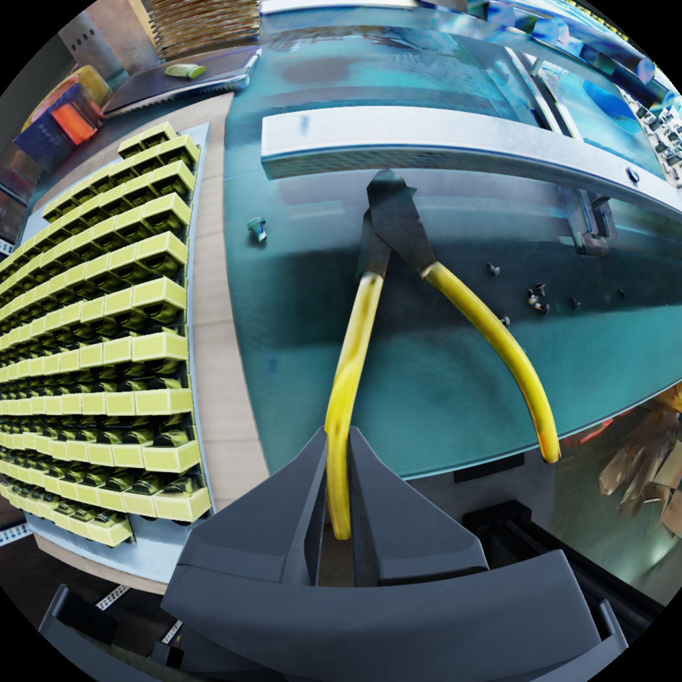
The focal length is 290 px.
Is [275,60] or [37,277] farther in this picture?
[275,60]

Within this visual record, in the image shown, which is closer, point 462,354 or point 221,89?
point 462,354

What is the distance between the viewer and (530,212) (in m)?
0.141

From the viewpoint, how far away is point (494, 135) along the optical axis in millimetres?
86

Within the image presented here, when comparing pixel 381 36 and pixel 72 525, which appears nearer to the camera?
pixel 72 525

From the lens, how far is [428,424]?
0.409 ft

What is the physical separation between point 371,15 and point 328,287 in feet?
0.599

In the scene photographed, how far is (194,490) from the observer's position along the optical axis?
10.6 cm

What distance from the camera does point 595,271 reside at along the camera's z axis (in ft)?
0.445

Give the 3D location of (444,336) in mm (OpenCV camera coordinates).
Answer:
(49, -2, 130)

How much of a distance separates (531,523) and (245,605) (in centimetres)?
68.3

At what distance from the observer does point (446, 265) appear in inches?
5.34

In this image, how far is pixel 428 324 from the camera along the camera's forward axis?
5.17 inches

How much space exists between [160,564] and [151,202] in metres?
0.199

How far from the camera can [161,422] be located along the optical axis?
4.05 inches

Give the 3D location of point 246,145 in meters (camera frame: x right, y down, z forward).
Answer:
(-0.061, -0.125, 0.150)

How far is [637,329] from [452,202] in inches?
6.57
